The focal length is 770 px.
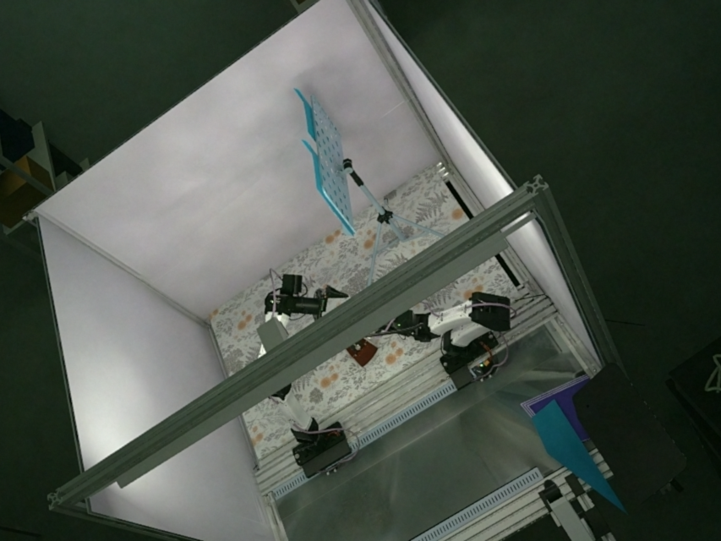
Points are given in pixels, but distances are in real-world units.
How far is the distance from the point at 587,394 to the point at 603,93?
1937mm

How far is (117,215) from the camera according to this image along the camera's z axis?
2575mm

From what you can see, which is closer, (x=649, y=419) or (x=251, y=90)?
(x=649, y=419)

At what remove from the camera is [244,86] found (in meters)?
2.400

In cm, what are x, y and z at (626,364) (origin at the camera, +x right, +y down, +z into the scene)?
(107.7, 38.2, 313.5)

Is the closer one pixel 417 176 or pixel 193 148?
pixel 193 148

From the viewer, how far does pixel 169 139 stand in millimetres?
2432

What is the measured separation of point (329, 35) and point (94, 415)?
1.330 metres

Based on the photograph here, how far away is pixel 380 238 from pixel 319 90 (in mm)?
680

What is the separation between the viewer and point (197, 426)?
180.4cm

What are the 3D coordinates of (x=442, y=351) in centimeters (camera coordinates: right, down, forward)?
(28.4, 28.0, 266.9)

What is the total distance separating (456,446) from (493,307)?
1.671 feet

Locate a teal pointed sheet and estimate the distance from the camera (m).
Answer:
(555,435), 2.339 m

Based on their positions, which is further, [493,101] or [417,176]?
[493,101]

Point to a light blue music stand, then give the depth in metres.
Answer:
(340,172), 2.464 metres

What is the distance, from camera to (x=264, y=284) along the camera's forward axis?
122.31 inches

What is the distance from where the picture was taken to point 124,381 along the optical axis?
2.302 meters

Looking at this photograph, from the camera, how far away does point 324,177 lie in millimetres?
2302

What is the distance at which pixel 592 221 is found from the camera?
136.89 inches
